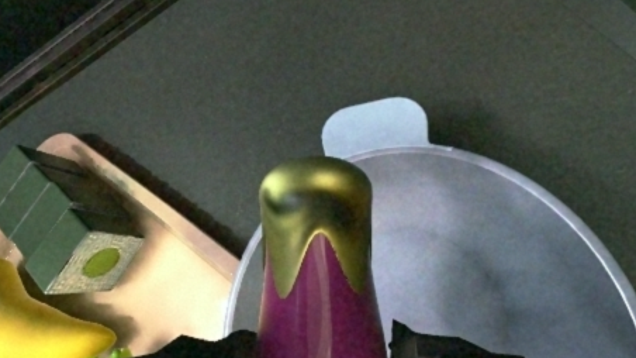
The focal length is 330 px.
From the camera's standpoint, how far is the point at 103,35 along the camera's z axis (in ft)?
0.783

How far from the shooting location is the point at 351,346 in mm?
62

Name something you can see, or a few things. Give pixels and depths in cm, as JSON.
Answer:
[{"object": "toy eggplant", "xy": [318, 223], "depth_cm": 5.9}, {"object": "sushi roll", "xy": [89, 237], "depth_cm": 15.8}, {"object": "green sushi slice", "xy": [31, 195], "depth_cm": 17.5}]

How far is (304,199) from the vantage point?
0.193 ft

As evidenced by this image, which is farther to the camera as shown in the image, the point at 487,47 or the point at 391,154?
the point at 487,47

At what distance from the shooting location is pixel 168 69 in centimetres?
22.2

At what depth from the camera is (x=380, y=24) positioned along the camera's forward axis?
0.182m

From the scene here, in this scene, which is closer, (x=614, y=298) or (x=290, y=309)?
(x=290, y=309)

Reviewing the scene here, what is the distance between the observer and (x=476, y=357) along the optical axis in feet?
0.173

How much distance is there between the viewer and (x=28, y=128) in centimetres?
25.0

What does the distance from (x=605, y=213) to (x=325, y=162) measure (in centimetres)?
13.4

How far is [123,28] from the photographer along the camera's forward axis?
23.6cm

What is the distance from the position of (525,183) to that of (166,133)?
195mm

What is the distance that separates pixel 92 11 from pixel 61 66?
4.9 cm

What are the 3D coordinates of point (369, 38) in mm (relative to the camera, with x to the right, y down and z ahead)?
(28, -78, 183)

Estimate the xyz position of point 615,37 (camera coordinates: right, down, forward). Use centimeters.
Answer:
(13.2, -6.3, 14.8)

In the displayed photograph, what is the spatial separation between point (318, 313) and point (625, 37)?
0.598ft

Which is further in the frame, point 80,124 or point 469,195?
point 80,124
